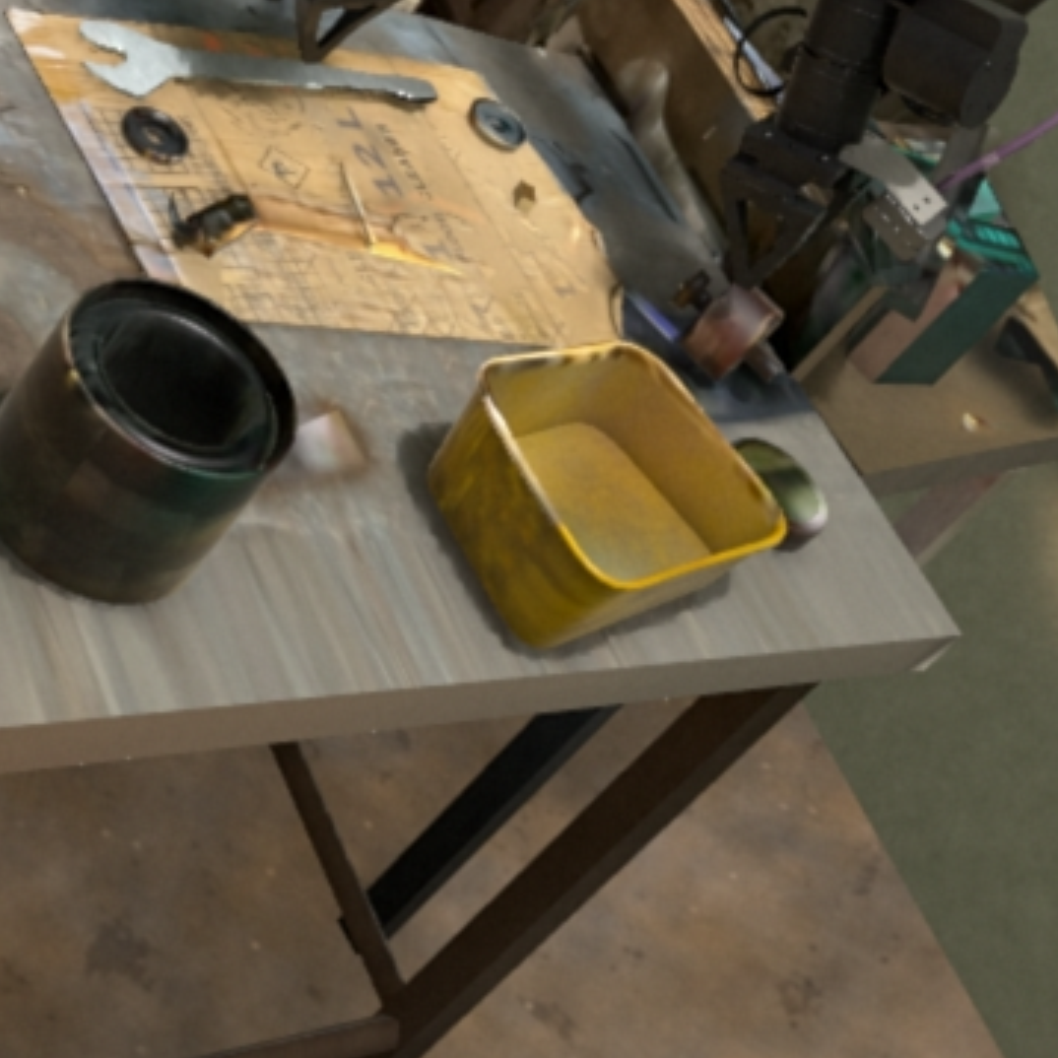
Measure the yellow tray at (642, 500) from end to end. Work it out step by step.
Actual size ≈ 15.6 cm
Endpoints: (521, 354), (663, 602)
Size in pixels = √((663 − 521)² + (602 − 354)²) = 286 px
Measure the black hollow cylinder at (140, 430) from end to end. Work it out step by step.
Actual size ≈ 15.2 cm
Endpoints: (35, 570), (230, 311)
Size in pixels = √((230 − 35)² + (570 − 311)²) = 324 px
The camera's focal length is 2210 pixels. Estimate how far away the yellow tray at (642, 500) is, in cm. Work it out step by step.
Depth = focal length × actual size / size in pixels = 2210 × 15.6 / 286 = 120.5 cm
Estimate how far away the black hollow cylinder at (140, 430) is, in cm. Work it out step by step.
Depth = focal length × actual size / size in pixels = 2210 × 15.2 / 324 = 103.7 cm
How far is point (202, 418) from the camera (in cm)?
104.6
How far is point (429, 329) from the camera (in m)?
1.310
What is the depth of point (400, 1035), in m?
1.645
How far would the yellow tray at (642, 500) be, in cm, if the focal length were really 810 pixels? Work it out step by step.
Depth = focal length × actual size / size in pixels = 810 × 15.6 / 286 = 44.2 cm
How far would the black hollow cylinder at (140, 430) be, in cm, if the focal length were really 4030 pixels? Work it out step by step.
Depth = focal length × actual size / size in pixels = 4030 × 15.2 / 324 = 189.1 cm
